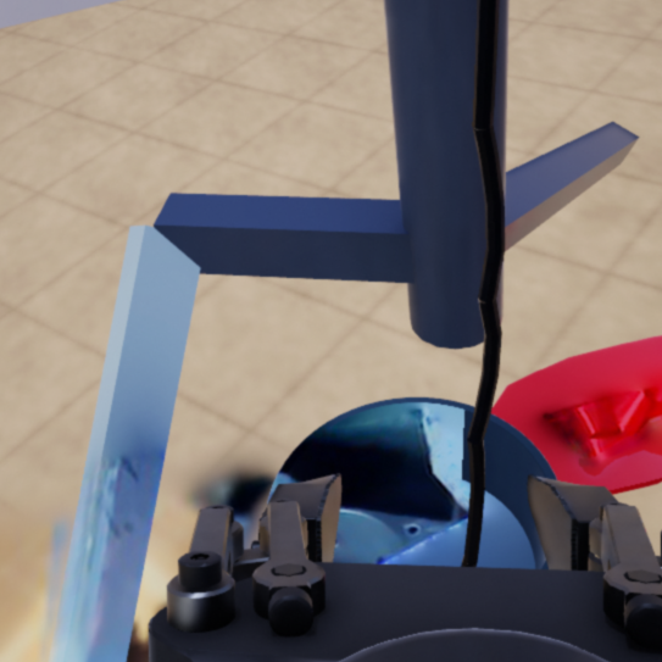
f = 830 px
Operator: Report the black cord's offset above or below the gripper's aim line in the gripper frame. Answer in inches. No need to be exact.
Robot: 1 in up
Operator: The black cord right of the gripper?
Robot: yes
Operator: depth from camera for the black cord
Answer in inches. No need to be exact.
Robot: 11 in
